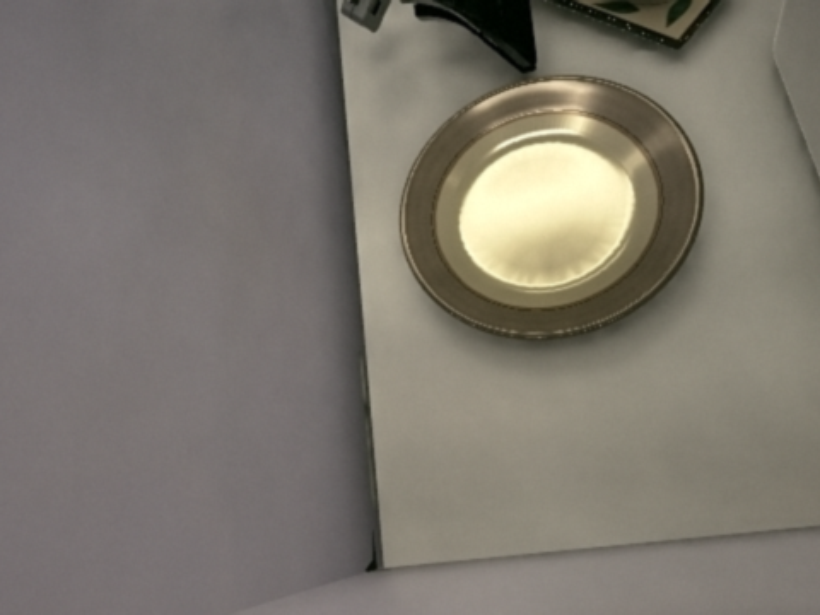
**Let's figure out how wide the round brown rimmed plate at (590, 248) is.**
225 mm.

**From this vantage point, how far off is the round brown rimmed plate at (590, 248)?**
404 mm.

